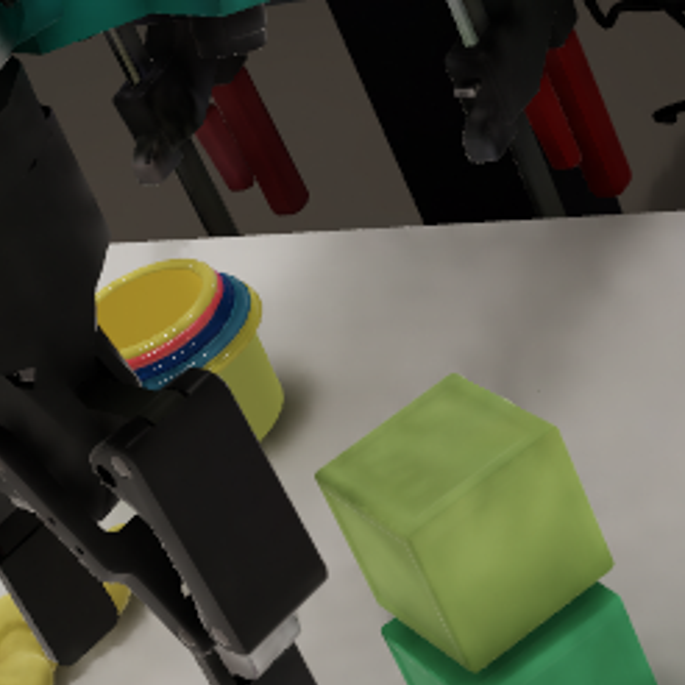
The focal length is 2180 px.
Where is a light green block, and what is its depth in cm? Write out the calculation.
Location: (474, 480)
Endpoints: (393, 414), (543, 620)
Span in pixels = sqrt((543 - 393)^2 + (620 - 414)^2) = 255 px
Actual span ≈ 7.4 cm
Depth = focal length * actual span / span in pixels = 2180 * 7.4 / 255 = 63.3 cm
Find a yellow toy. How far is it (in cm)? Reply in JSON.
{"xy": [9, 658], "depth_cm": 78.3}
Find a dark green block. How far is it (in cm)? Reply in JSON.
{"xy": [569, 678], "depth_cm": 62.4}
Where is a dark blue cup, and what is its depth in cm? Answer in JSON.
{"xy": [226, 304], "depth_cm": 84.5}
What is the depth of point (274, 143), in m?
1.08
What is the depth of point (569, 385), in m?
0.81
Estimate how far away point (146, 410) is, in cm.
44.6
